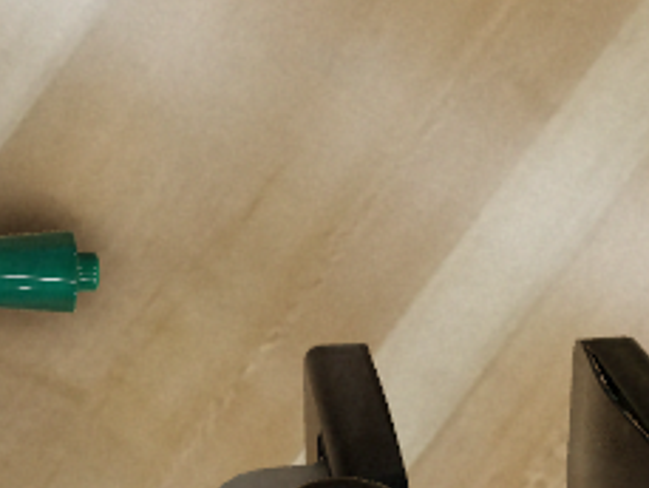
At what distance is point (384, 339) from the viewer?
0.35 meters

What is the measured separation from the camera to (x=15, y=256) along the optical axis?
0.30 m

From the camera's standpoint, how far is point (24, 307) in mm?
306

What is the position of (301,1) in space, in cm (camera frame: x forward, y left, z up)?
(32.5, 0.5, 5.7)

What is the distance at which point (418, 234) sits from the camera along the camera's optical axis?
1.127 feet

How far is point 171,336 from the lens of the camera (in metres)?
0.33

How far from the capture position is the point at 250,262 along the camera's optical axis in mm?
333

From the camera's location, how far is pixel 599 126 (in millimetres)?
352

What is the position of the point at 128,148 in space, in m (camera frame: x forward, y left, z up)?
(0.320, 0.046, 0.022)

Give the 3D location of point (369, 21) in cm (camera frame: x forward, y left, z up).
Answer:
(33.1, -1.0, 5.3)

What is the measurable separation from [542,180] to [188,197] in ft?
0.29

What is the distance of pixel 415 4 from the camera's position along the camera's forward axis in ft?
1.09

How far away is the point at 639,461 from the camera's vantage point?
5.60 inches
